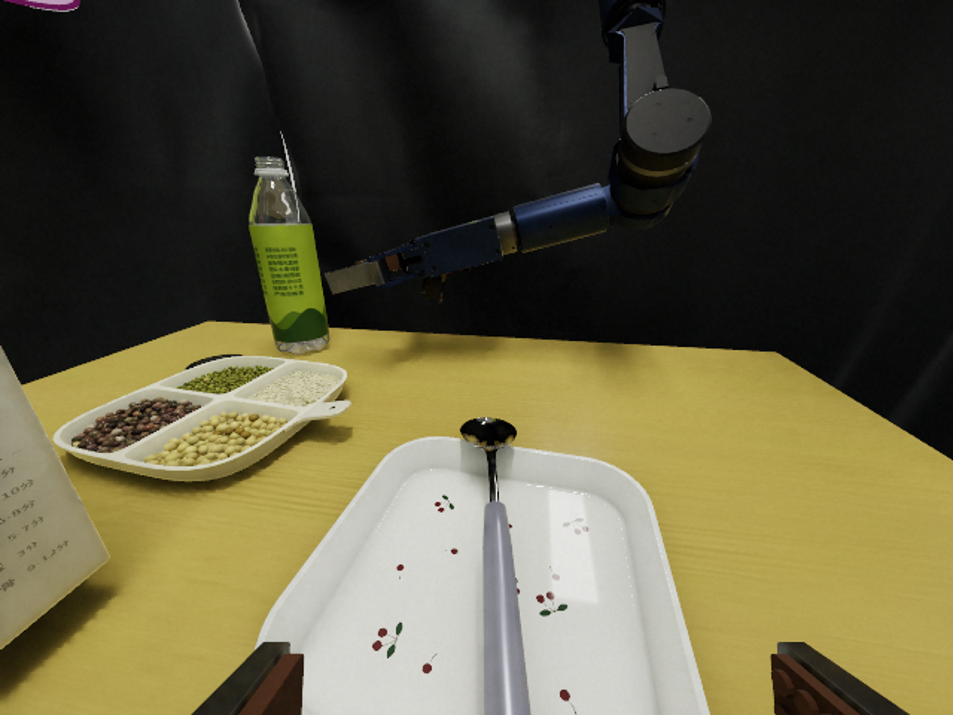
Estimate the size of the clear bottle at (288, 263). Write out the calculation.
True size ≈ 20.5 cm
Opposite edges: (265, 156), (308, 350)
Apparent size = √((308 - 265)² + (350 - 156)²) = 199 px
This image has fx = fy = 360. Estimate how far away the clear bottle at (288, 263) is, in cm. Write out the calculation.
Distance from the camera = focal length × true size / apparent size = 360 × 20.5 / 199 = 37.1 cm
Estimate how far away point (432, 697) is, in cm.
12.8
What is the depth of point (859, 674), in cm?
13.9
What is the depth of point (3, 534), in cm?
12.6
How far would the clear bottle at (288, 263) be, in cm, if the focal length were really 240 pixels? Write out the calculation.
Distance from the camera = focal length × true size / apparent size = 240 × 20.5 / 199 = 24.7 cm
